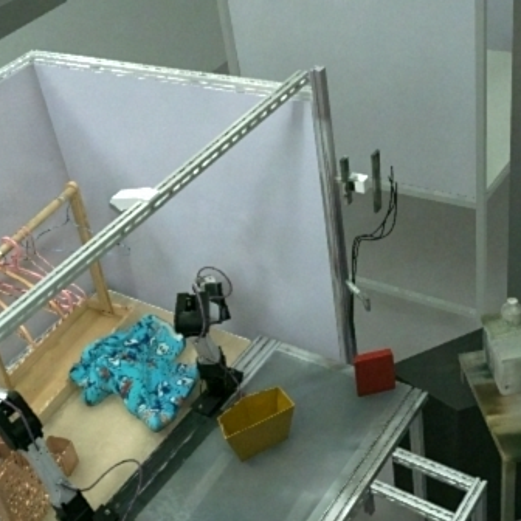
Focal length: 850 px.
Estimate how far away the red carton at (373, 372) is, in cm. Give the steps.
True size ≈ 11.6 cm
Edges: (355, 375), (393, 370)
Size in pixels = √((393 - 355)² + (375 - 370)²) = 38 px
Depth = focal length · true size / size in pixels = 850 · 11.6 / 38 = 259.5 cm
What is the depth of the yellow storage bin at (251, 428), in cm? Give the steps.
True size ≈ 22.1 cm
Edges: (225, 438), (294, 404)
Size in pixels = √((294 - 225)² + (438 - 404)²) = 77 px
Depth = focal length · true size / size in pixels = 850 · 22.1 / 77 = 244.0 cm
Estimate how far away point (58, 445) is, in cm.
255.5
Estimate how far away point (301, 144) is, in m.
2.261
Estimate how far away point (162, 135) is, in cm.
259.9
